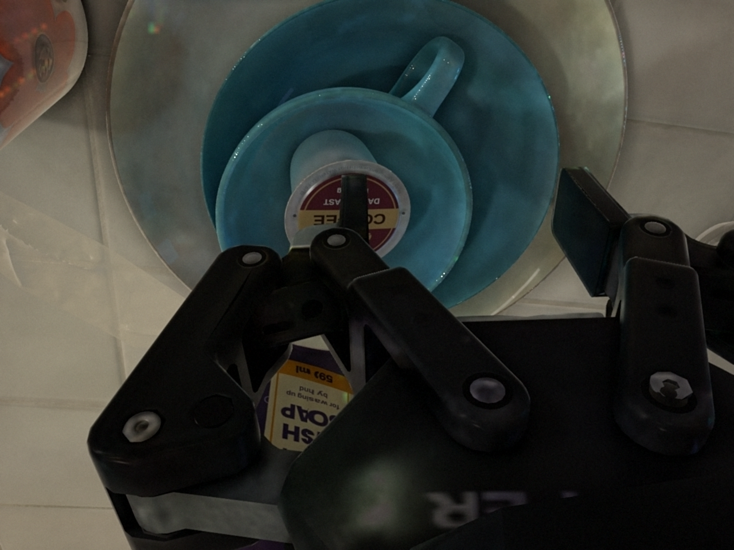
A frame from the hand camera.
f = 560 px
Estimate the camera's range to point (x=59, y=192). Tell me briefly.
Roughly 27.5 cm.
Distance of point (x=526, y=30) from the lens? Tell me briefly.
Estimated at 23.5 cm.
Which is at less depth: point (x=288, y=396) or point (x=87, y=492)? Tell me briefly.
Point (x=288, y=396), it seems.
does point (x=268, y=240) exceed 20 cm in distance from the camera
yep
